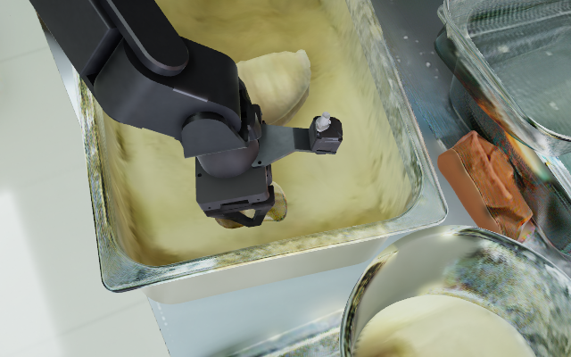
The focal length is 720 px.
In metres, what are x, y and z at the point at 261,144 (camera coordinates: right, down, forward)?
(-0.022, -0.032, 0.658)

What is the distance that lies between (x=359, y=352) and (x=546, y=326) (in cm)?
18.6

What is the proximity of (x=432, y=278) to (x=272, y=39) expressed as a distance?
0.347 m

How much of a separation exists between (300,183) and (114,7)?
0.326 meters

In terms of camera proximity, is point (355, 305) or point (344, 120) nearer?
point (355, 305)

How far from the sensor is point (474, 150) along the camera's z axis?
78.8 cm

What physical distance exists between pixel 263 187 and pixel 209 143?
0.245 feet

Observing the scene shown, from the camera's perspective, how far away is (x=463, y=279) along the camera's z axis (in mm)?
741

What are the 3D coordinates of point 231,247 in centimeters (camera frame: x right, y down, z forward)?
(-5.7, 7.3, 75.3)

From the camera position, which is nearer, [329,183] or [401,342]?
[401,342]

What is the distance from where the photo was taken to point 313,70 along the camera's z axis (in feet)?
2.812

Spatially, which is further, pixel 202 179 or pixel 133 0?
pixel 202 179

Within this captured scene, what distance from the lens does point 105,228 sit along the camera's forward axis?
64.0cm

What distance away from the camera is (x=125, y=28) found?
530mm

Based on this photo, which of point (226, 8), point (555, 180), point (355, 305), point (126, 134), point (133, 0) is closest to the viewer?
point (133, 0)

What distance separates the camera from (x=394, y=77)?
2.417 ft

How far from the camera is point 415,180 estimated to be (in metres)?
0.694

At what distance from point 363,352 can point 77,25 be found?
16.47 inches

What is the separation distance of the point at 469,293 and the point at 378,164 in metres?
0.166

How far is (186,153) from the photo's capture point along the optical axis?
23.56 inches

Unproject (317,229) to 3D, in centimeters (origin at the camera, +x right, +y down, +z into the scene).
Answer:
(3.4, 5.5, 76.8)

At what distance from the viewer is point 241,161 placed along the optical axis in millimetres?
637

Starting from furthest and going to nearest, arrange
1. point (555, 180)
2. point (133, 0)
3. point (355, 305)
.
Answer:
1. point (555, 180)
2. point (355, 305)
3. point (133, 0)
